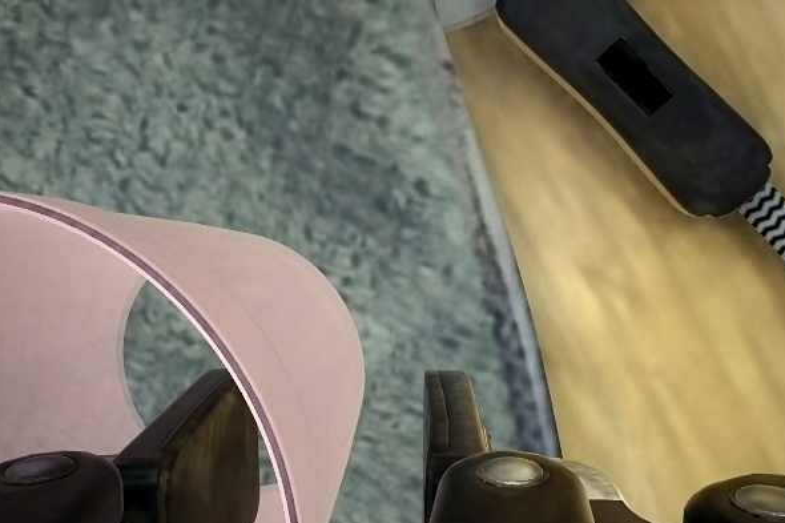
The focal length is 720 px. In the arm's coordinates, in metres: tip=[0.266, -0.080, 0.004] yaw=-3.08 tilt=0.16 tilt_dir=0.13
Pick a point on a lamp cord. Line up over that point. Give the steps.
Lamp cord: at (657, 91)
Where the gripper would land: (394, 365)
Offset right in the image: about 0.048 m
Offset up in the image: about 0.053 m
Image right, in the arm's axes = (cos(yaw), sin(yaw)) = (cos(-3.08), sin(-3.08)) = (-0.998, -0.062)
Image up, in the arm's axes = (-sin(yaw), cos(yaw)) = (0.062, -0.998)
Move = offset right * image right + offset up * image up = 0.048 * (-0.998, -0.062) + 0.053 * (0.062, -0.998) = (-0.045, -0.056) m
Goal = tip + move = (0.266, -0.080) + (-0.045, -0.056) = (0.221, -0.136) m
Length of the move = sqrt((-0.045)^2 + (-0.056)^2) = 0.072 m
Already lined up (within 0.02 m)? 0.072 >= 0.02, so no
